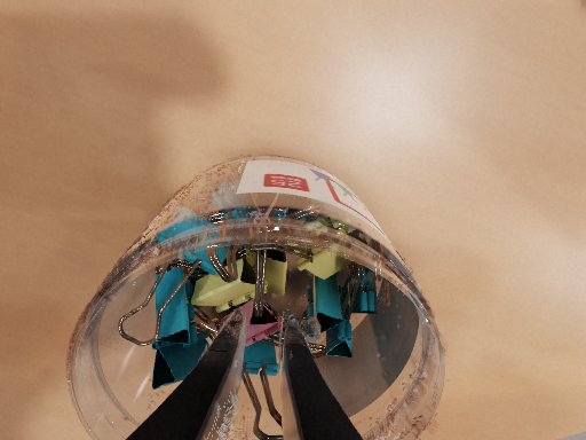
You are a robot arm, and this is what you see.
Operator: quick q: the pink binder clip @ (256, 303) under 6 centimeters from the cam? Return a boolean.
Robot: False
Operator: Let me know the depth of the point at (68, 10). In centimetres, please. Roughly is fine.
Robot: 11 centimeters.
Operator: Estimate how far from the lens the point at (172, 78) is. In centimetres, please. Roughly is fine.
Robot: 11 centimeters.
Operator: In this picture, how far from the camera is the point at (36, 14) in centimetres? Roughly is fine.
Robot: 11 centimeters.
Operator: I'd like the distance from the camera to the point at (533, 221). In centimetres, please. Roughly is fine.
Robot: 15 centimeters.
Operator: Let me check the distance from the pink binder clip @ (256, 303) to the point at (36, 14). In centimetres, please. Roughly is fine.
Robot: 12 centimeters.
Operator: Is the distance from the camera to the point at (8, 339) smaller than the distance from the camera to the point at (235, 45)? Return a boolean.
Robot: False
